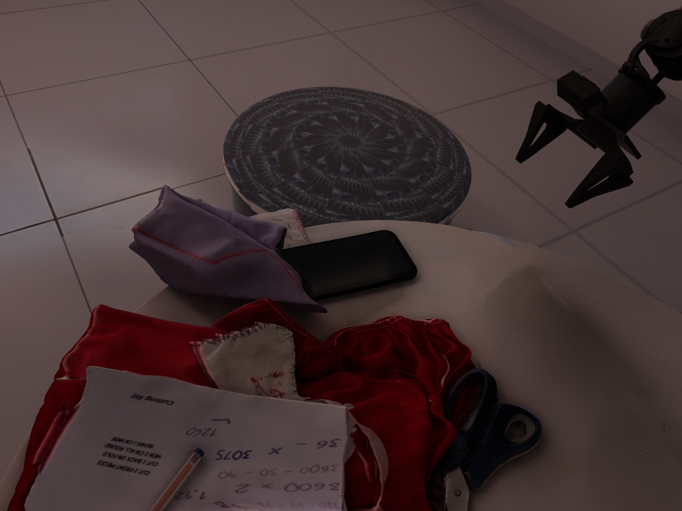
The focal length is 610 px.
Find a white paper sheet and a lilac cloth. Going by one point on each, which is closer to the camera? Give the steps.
White paper sheet: at (310, 446), depth ~ 47.9 cm
Lilac cloth: at (178, 249), depth ~ 61.9 cm
Depths: 47.9 < 61.9
Answer: white paper sheet
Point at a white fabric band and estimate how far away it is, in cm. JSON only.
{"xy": [377, 448], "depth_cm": 49.9}
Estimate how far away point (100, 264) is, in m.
1.534
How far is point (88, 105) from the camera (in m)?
2.061
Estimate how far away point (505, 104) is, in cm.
236.0
